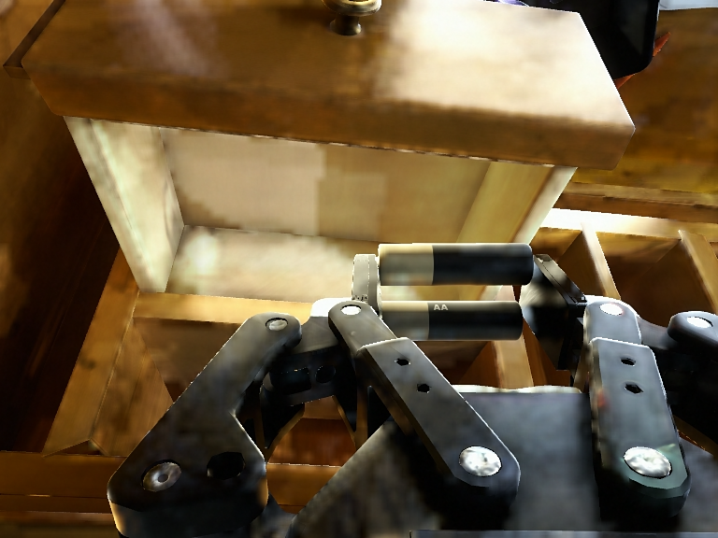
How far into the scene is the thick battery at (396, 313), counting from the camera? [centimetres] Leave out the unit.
16.5
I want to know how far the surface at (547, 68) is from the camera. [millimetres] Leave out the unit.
184
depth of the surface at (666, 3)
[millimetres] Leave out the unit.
360
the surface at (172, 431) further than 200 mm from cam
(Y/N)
N
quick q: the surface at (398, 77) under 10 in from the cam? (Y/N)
Y
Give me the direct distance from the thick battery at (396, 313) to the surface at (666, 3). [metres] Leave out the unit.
0.356
